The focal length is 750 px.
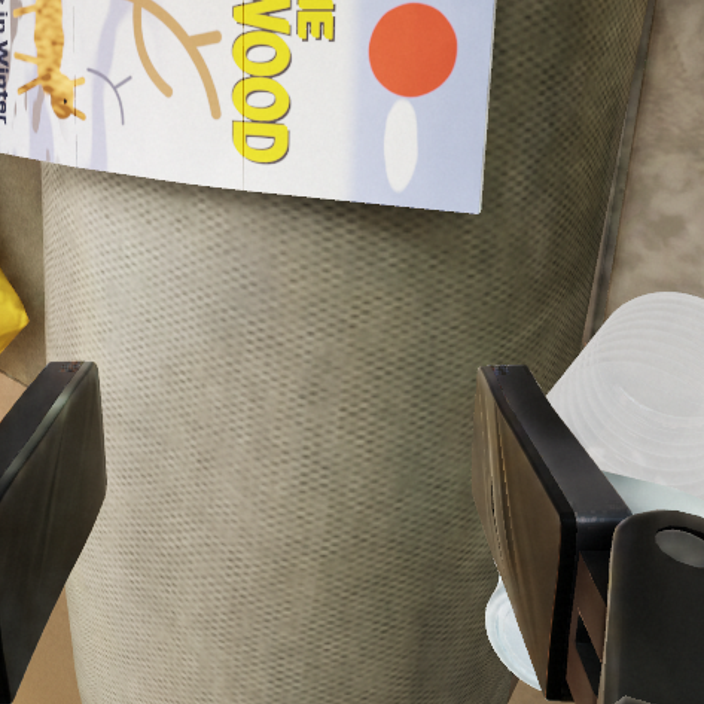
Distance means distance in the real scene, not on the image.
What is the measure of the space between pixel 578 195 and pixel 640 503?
224mm

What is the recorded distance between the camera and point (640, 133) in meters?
0.318

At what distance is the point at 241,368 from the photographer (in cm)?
27.6

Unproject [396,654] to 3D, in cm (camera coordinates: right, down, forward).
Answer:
(1.7, 12.0, 33.1)

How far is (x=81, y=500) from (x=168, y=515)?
22.7 centimetres

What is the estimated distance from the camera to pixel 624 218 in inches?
13.15

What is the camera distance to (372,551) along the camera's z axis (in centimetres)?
30.3

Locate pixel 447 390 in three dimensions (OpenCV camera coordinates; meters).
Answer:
(0.034, 0.012, 0.281)

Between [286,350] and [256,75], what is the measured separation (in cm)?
9.6

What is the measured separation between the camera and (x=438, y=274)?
258 millimetres

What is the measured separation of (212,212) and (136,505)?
5.53 inches

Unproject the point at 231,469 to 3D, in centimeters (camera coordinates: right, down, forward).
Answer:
(-4.6, 4.3, 29.4)

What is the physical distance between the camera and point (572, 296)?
318 millimetres

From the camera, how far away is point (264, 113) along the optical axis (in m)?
0.226

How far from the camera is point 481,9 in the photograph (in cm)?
19.3

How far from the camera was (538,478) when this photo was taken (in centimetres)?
8.2
